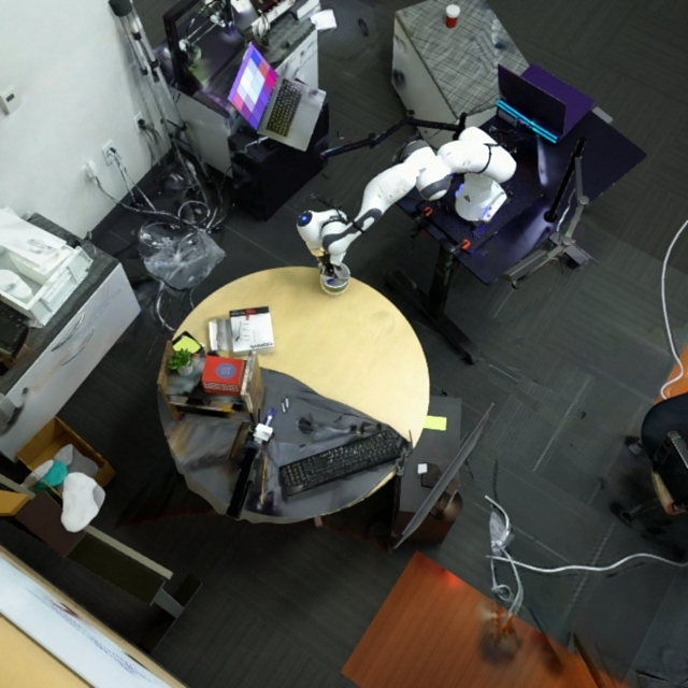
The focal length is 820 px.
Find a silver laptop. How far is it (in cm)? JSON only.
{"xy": [252, 94], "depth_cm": 388.9}
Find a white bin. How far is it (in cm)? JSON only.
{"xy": [40, 281], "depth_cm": 350.1}
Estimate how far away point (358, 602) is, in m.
3.545
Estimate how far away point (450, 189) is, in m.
3.439
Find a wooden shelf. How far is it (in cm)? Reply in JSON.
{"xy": [192, 390], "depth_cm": 289.3}
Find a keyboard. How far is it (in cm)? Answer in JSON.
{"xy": [372, 449], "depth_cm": 302.0}
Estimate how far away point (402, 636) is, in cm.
348.6
